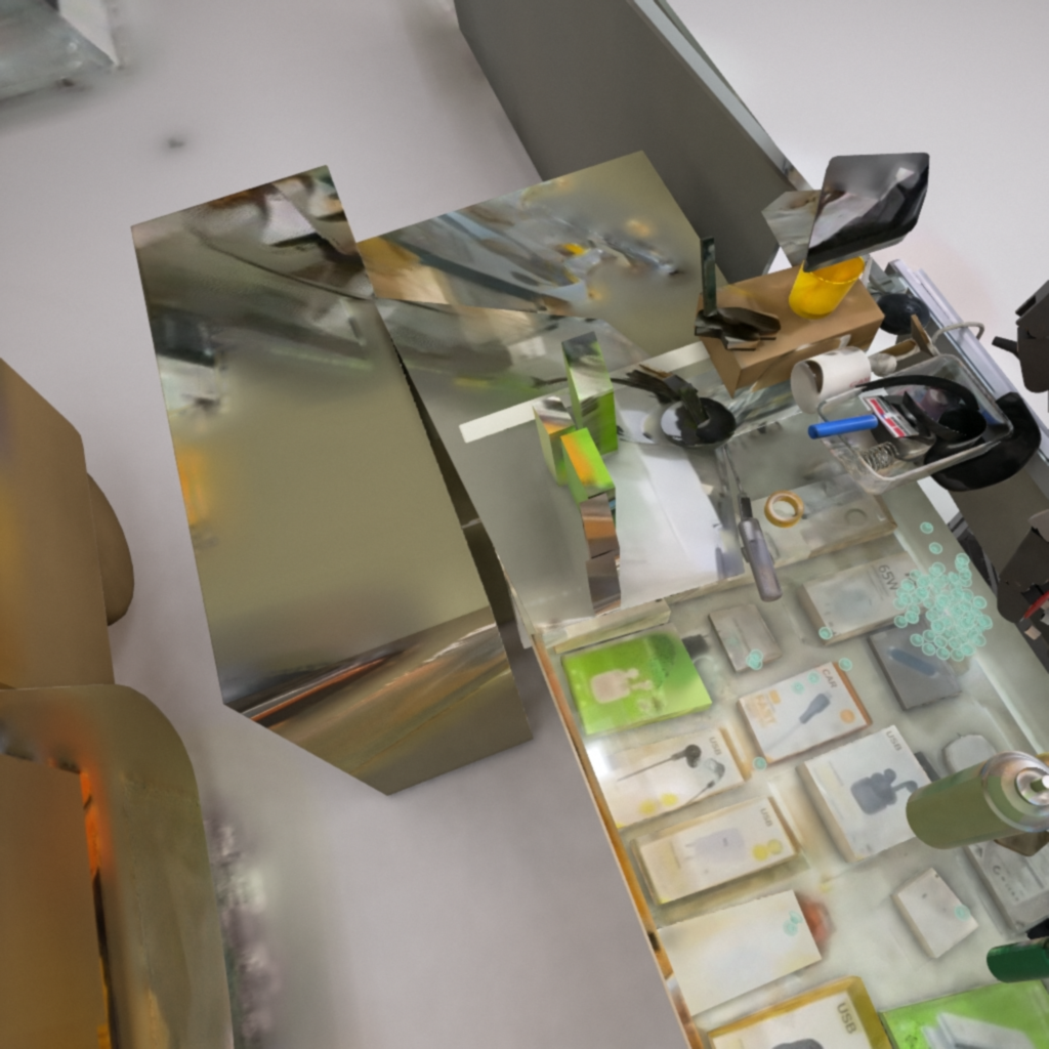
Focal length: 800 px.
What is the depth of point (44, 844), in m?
1.024
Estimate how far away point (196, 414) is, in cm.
107.1
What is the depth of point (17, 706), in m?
1.073
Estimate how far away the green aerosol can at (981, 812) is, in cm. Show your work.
Physical size ~ 6.6 cm
Opposite edges: (972, 765), (987, 840)
Apparent size = sqrt((987 - 972)**2 + (840 - 765)**2) = 76 px
Depth = focal length * physical size / apparent size = 800 * 6.6 / 76 = 69.5 cm
